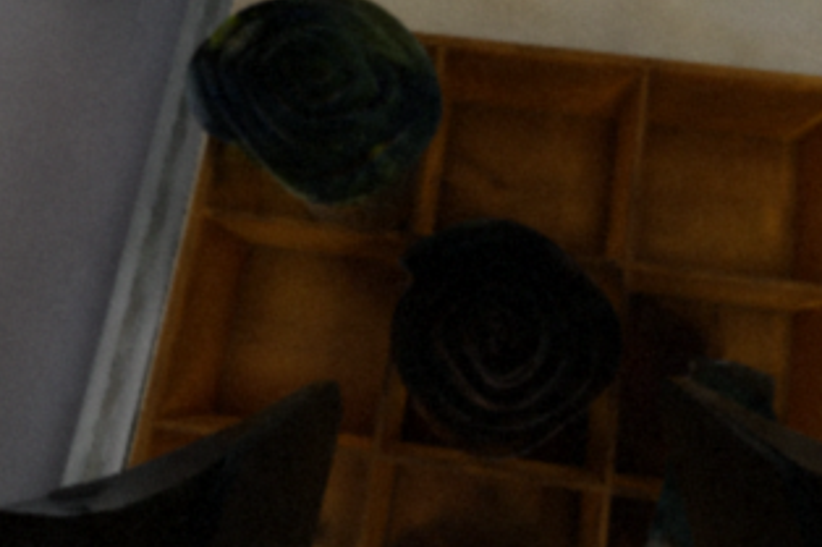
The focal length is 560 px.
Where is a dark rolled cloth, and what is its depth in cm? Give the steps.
Pixel: (456, 325)
Opposite edges: (426, 238), (565, 423)
Size in the image = sqrt((565 - 426)^2 + (423 - 238)^2) = 231 px
True size: about 8.0 cm
Depth = focal length * true size / size in the image = 560 * 8.0 / 231 = 19.4 cm
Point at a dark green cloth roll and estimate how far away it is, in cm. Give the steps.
Pixel: (273, 69)
Opposite edges: (265, 177), (395, 18)
Size in the image = sqrt((395 - 265)^2 + (177 - 18)^2) = 205 px
True size: about 7.7 cm
Depth = focal length * true size / size in the image = 560 * 7.7 / 205 = 21.0 cm
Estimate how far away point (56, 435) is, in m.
0.288
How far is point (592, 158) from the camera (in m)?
0.267
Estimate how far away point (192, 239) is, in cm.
21.7
